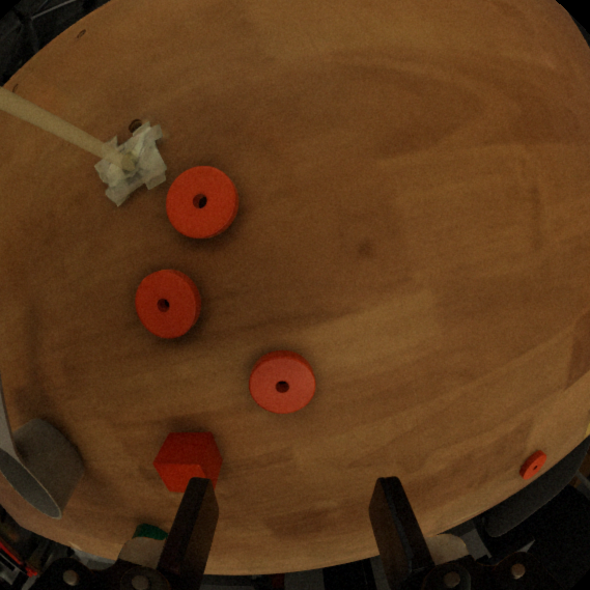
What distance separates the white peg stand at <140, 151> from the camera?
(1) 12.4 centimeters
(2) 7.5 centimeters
(1) 12.4 centimeters
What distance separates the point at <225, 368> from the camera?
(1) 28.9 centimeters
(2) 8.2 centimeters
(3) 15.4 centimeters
(3) 15.4 centimeters
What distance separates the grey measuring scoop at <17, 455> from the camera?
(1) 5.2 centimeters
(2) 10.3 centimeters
(2) 10.3 centimeters
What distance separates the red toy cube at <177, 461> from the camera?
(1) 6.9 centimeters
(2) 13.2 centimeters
(2) 13.2 centimeters
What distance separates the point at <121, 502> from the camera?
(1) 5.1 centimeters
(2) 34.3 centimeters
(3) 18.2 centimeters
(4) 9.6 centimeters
(3) 18.2 centimeters
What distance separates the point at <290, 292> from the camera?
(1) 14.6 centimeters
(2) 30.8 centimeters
(1) 14.6 centimeters
